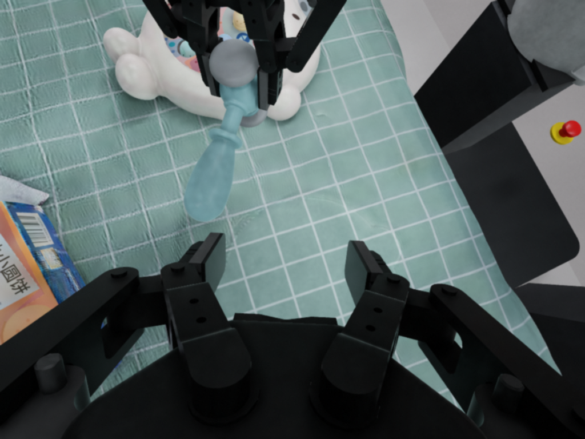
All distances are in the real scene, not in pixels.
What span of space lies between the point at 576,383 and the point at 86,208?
2.640 ft

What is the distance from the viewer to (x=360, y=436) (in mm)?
56

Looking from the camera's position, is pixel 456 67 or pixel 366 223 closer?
pixel 366 223

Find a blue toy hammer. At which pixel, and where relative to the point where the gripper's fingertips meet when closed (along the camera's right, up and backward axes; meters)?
(241, 103), offset (-0.035, 0.106, -0.069)

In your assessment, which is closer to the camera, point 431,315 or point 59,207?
point 431,315

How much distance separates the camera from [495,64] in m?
0.463

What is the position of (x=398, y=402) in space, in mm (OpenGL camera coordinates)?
(23, -39, -63)

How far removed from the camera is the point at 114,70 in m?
0.377

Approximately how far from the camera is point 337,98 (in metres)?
0.395

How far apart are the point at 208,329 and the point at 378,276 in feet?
0.223

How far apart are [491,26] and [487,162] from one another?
618mm

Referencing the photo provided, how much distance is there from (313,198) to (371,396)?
32.1 cm

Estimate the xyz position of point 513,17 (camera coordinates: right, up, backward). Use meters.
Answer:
(0.314, 0.287, -0.420)

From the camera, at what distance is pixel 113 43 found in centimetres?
32.7

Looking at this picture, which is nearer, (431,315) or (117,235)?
(431,315)

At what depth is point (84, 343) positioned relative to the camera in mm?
80

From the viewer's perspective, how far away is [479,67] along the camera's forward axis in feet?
1.611

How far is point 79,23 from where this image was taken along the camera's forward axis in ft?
1.277
